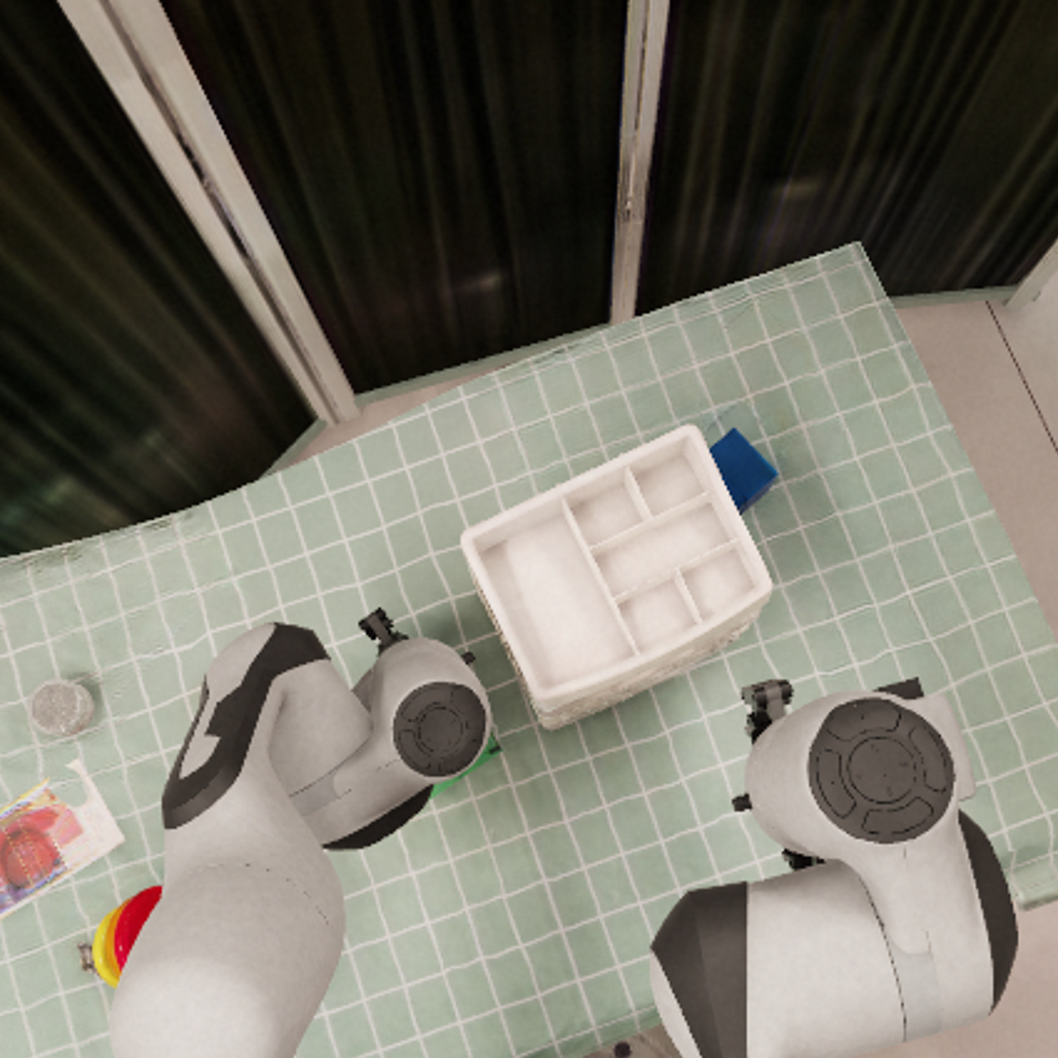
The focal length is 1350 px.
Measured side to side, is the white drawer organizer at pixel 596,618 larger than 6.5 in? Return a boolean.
True

